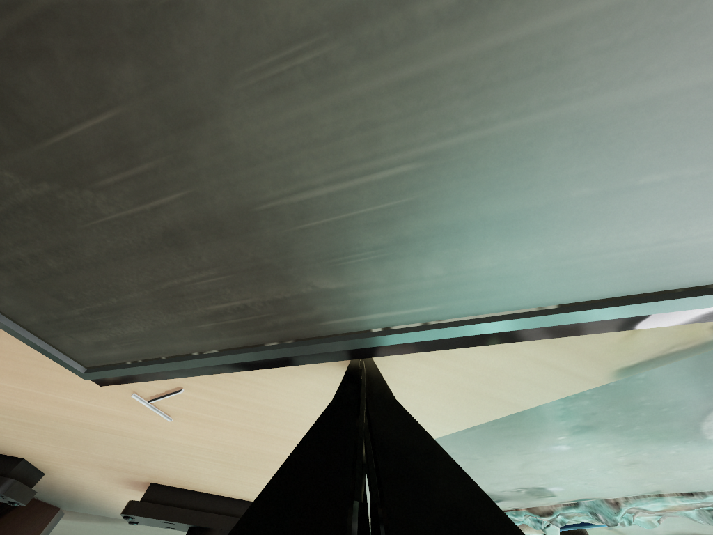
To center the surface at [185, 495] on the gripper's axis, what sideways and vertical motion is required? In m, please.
The gripper should go 0.19 meters to the left and 0.25 meters down.
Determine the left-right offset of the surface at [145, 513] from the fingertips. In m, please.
Probably 0.22 meters to the left.
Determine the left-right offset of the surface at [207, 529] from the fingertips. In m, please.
Probably 0.16 meters to the left.
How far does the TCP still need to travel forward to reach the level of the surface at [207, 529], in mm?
That'd be 58 millimeters.
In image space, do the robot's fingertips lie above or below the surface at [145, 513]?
In the picture, the robot's fingertips are above the surface at [145, 513].
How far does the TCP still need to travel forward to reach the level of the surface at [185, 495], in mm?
That'd be 78 millimeters.
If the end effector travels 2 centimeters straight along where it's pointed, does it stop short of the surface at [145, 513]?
yes
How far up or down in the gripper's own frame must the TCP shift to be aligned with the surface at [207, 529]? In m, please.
The up/down offset of the surface at [207, 529] from the tool axis, in the gripper's own frame, is 0.27 meters down.
